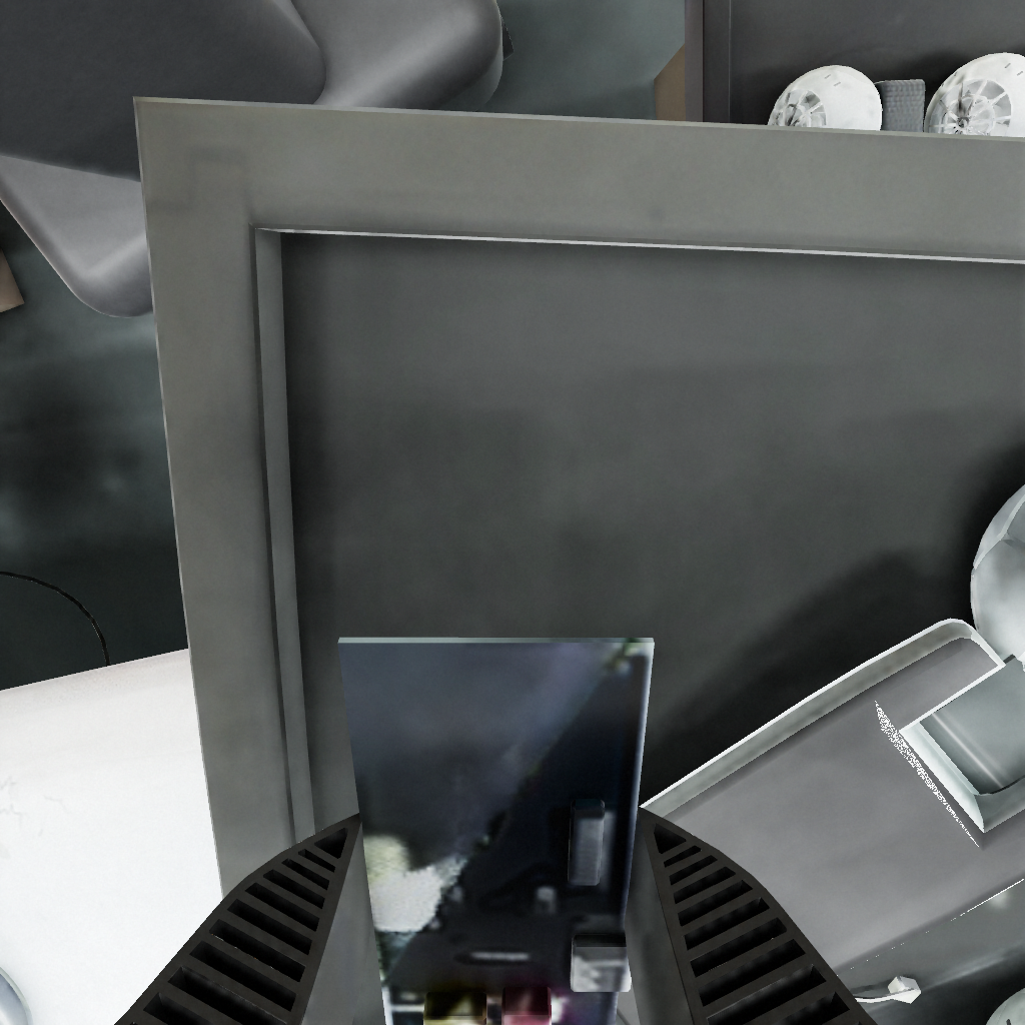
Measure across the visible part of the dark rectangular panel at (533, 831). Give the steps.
Physical size ~ 4.1 cm
Edges: (362, 831), (634, 831)
Apparent size = 634 - 362 = 272 px
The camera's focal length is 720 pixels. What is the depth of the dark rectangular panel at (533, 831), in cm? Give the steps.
Depth = focal length * physical size / apparent size = 720 * 4.1 / 272 = 10.9 cm
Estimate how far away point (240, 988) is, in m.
0.09
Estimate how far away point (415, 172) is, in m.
0.12
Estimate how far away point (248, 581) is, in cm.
14.4
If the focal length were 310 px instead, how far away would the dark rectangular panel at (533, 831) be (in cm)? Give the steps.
Depth = focal length * physical size / apparent size = 310 * 4.1 / 272 = 4.7 cm
